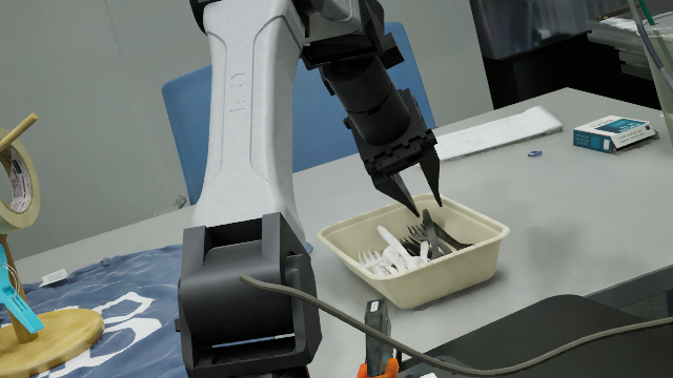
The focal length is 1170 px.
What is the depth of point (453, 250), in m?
1.275
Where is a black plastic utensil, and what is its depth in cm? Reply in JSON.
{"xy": [434, 247], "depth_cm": 123.7}
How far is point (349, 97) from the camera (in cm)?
117.8
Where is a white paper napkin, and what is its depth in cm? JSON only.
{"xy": [476, 138], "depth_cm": 169.7}
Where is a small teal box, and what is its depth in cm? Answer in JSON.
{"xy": [617, 135], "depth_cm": 148.0}
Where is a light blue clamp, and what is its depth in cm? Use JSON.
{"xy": [26, 314], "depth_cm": 124.1}
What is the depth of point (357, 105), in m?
1.187
